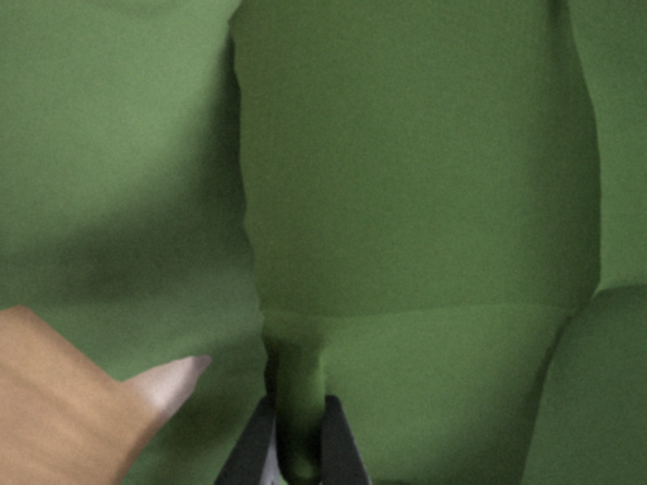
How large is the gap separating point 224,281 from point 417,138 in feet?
0.211

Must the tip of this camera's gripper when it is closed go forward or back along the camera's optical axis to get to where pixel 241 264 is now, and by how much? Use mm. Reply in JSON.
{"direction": "forward", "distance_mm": 26}

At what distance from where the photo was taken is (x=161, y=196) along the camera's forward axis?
10.0cm

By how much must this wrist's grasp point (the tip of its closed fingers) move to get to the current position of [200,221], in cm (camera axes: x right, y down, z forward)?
(-2.3, -4.0, 0.8)

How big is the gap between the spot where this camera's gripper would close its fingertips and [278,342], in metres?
0.019

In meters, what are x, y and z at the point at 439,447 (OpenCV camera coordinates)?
(0.030, 0.053, 0.125)

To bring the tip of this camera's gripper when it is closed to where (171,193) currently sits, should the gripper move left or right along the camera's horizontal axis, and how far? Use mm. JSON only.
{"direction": "left", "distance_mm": 27}

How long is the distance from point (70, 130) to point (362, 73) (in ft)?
0.168

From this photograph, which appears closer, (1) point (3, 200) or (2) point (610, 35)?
(1) point (3, 200)

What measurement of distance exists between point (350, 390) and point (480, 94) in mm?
66

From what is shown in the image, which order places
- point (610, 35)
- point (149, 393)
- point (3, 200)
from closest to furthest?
1. point (3, 200)
2. point (610, 35)
3. point (149, 393)

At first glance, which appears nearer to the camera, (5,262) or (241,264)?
(5,262)

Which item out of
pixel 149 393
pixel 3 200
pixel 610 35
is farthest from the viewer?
pixel 149 393

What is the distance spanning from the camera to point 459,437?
0.123 metres

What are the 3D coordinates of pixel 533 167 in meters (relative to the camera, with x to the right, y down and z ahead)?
(0.043, -0.015, 0.099)

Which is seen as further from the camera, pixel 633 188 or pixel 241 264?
pixel 241 264

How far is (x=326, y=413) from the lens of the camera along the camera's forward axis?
0.295 ft

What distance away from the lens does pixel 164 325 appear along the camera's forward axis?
0.437 feet

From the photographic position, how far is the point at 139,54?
0.079m

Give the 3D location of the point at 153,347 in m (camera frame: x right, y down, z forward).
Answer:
(-0.050, 0.031, 0.143)

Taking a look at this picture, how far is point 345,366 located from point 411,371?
17mm

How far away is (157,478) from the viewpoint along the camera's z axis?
0.562 feet

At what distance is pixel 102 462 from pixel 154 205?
0.364 ft

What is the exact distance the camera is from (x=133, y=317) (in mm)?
126

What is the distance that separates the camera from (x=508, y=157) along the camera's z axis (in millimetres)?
98

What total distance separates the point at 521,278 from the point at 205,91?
73mm

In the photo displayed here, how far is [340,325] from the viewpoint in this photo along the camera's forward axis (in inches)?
3.63
